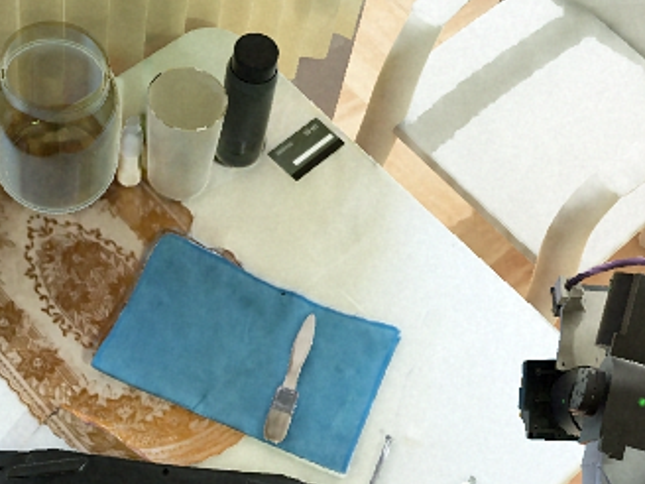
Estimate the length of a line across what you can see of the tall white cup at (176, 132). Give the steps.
True size ≈ 8.0 cm
Edges: (147, 132), (219, 132)
Size in pixels = 219 − 147 = 72 px
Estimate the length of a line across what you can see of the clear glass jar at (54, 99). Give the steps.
True size ≈ 21.5 cm
Edges: (54, 20), (54, 212)
Size in pixels = 212 − 20 = 192 px
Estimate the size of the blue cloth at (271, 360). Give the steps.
True size ≈ 29.6 cm
Edges: (128, 299), (373, 403)
Size in pixels = √((373 − 128)² + (403 − 299)²) = 266 px
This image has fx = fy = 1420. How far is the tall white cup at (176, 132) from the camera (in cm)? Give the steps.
Distance = focal length × true size ÷ size in pixels = 1420 × 8.0 ÷ 72 = 157.8 cm
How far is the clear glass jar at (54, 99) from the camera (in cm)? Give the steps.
Distance = focal length × true size ÷ size in pixels = 1420 × 21.5 ÷ 192 = 159.0 cm
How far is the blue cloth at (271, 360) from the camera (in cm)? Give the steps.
Distance = focal length × true size ÷ size in pixels = 1420 × 29.6 ÷ 266 = 158.0 cm
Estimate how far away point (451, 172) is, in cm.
207.7
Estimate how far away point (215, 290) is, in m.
1.605
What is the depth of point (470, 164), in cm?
208.9
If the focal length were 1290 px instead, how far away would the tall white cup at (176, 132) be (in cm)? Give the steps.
Distance = focal length × true size ÷ size in pixels = 1290 × 8.0 ÷ 72 = 143.3 cm
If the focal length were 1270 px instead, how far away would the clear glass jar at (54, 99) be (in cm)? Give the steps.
Distance = focal length × true size ÷ size in pixels = 1270 × 21.5 ÷ 192 = 142.2 cm
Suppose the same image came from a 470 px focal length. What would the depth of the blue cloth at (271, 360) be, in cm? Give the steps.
Distance = focal length × true size ÷ size in pixels = 470 × 29.6 ÷ 266 = 52.3 cm
